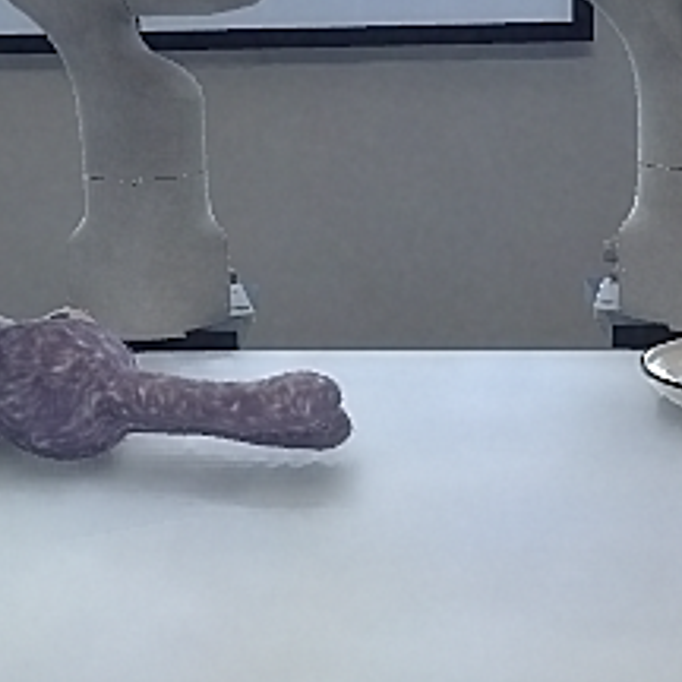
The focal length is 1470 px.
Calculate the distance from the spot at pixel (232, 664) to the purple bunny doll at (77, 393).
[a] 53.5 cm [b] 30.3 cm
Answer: [b] 30.3 cm
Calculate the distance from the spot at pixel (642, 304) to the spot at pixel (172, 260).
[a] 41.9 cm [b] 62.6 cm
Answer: [a] 41.9 cm
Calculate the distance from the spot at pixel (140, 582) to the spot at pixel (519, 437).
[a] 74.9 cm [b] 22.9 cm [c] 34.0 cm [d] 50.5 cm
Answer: [c] 34.0 cm
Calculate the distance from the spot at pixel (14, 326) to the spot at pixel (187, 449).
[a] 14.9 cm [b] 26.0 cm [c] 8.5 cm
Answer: [a] 14.9 cm
